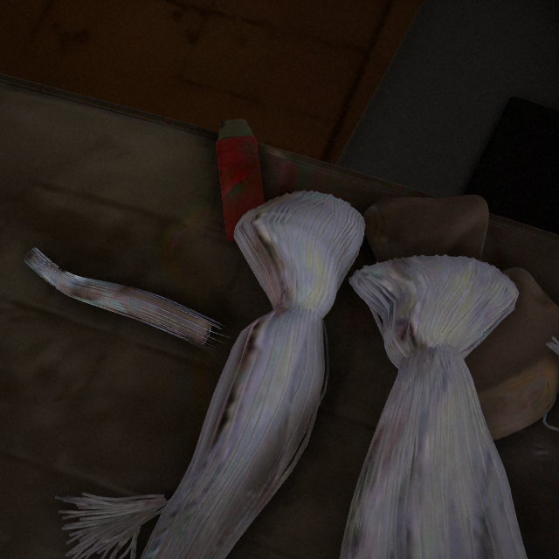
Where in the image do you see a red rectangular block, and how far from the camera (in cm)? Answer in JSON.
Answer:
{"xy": [239, 181], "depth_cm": 95.8}

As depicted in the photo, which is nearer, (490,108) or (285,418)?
(285,418)

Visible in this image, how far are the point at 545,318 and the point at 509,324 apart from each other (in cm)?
2.1

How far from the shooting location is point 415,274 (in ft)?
2.871

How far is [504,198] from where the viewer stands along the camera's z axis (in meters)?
1.515

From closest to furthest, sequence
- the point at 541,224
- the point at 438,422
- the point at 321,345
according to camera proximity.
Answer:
1. the point at 438,422
2. the point at 321,345
3. the point at 541,224

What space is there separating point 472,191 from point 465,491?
0.735 meters

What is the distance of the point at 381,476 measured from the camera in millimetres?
823

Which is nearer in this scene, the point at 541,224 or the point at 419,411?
the point at 419,411

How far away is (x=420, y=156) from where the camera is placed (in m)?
1.553

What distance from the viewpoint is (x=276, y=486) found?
851 mm

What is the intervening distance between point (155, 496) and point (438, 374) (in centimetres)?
16.6

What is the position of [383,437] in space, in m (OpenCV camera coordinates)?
(0.054, 0.082, 0.833)

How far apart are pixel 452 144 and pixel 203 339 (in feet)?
2.310

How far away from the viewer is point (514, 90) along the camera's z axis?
158.8 centimetres

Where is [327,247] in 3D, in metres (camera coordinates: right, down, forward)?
(0.027, -0.018, 0.898)

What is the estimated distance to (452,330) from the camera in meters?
0.853

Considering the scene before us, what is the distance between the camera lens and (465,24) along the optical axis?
163.4 cm
